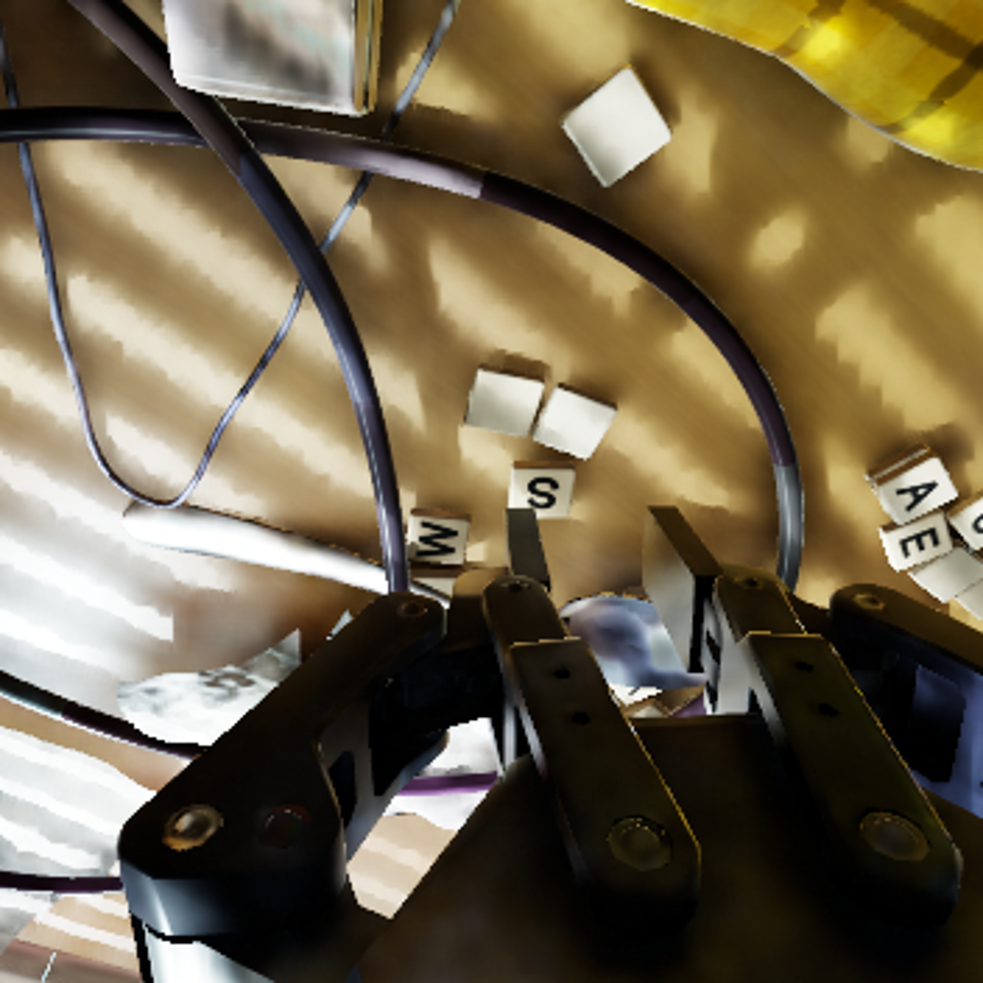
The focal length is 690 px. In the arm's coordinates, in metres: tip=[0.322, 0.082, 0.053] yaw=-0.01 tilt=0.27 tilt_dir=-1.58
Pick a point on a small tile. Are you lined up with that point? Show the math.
Small tile: at (554, 476)
Spot straight below the gripper: (569, 458)
Offset right in the image ~ -0.005 m
Offset up in the image ~ -0.003 m
Image right, in the arm's axes = (cos(yaw), sin(yaw)) = (cos(-0.01), sin(-0.01)) = (1.000, -0.010)
Image up, in the arm's axes = (-sin(yaw), cos(yaw)) = (0.010, 1.000)
Move = offset right * image right + offset up * image up = -0.005 * (1.000, -0.010) + (-0.003) * (0.010, 1.000) = (-0.005, -0.003) m
New position = tip + move = (0.322, 0.082) + (-0.005, -0.003) = (0.317, 0.079) m
Length of the move = sqrt((-0.005)**2 + (-0.003)**2) = 0.006 m
Lined up (within 0.02 m)? 0.006 < 0.02, so yes
